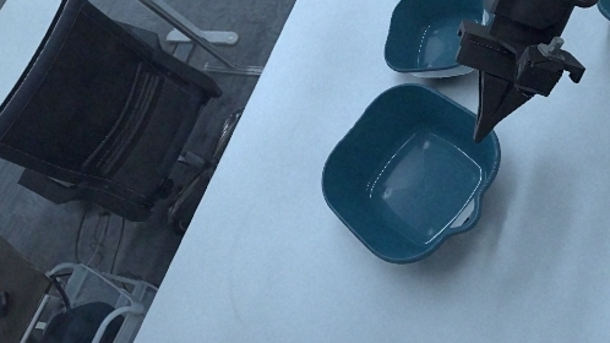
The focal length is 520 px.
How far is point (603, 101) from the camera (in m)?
0.64
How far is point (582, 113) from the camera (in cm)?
64.2
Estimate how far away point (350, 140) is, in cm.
74.3
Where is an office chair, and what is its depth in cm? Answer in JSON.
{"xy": [67, 99], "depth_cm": 136.6}
